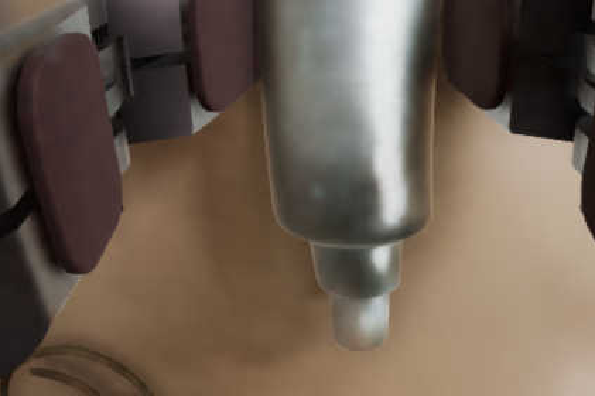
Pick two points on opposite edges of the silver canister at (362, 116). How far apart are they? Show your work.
Actual size ~ 4.1 cm
Opposite edges: (263, 111), (433, 120)
Size in pixels = sqrt((433 - 263)**2 + (120 - 111)**2) = 170 px
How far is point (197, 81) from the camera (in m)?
0.111
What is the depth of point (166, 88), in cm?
10.9
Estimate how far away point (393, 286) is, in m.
0.149
